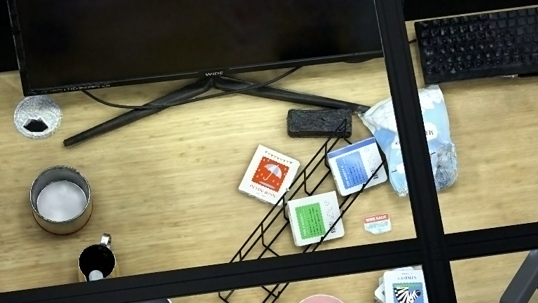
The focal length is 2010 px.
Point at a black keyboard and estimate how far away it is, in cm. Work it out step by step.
Pixel: (473, 55)
Edge pixels: (475, 14), (483, 78)
Span in pixels = √((483 - 475)² + (78 - 14)²) = 64 px
Actual span ≈ 13.1 cm
Depth = focal length · actual span / span in pixels = 2010 · 13.1 / 64 = 411.4 cm
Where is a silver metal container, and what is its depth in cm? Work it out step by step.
Pixel: (59, 193)
Edge pixels: (54, 166), (68, 235)
Span in pixels = √((68 - 54)² + (235 - 166)²) = 70 px
Actual span ≈ 13.5 cm
Depth = focal length · actual span / span in pixels = 2010 · 13.5 / 70 = 387.6 cm
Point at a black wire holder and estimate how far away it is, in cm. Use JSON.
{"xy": [305, 186], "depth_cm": 385.9}
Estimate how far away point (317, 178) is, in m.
3.899
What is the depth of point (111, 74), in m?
3.842
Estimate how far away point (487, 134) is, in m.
3.941
